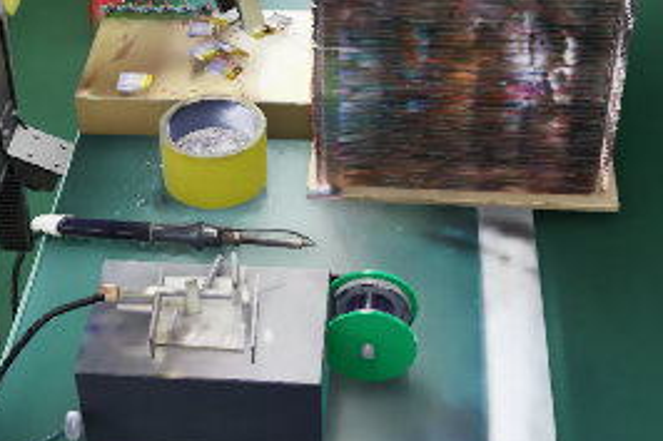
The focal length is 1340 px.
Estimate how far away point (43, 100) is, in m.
2.510
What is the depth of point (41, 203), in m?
2.277
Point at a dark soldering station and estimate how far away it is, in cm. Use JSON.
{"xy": [153, 357], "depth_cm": 86.5}
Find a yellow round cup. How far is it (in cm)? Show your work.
Pixel: (225, 188)
Endpoints: (162, 150), (266, 150)
Apparent size = 266 - 162 = 104 px
Physical size: about 8.5 cm
Distance = focal length * physical size / apparent size = 1340 * 8.5 / 104 = 109.5 cm
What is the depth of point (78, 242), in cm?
107.5
